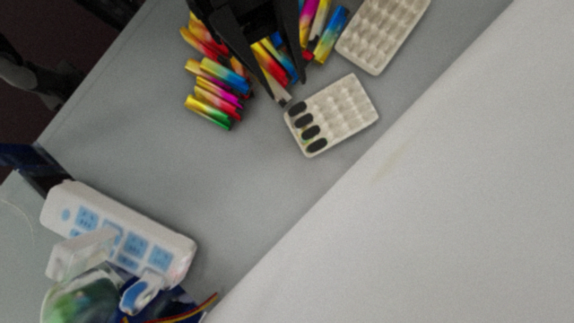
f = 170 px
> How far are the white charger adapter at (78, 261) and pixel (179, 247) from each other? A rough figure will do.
I'd say 4 inches.
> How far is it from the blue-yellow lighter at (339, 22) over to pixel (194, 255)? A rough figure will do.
Estimated: 16 inches.
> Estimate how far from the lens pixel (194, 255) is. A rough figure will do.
That's 11 inches.
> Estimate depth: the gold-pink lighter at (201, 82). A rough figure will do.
Roughly 10 inches.
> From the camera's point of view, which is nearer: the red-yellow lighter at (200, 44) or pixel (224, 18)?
Pixel (224, 18).
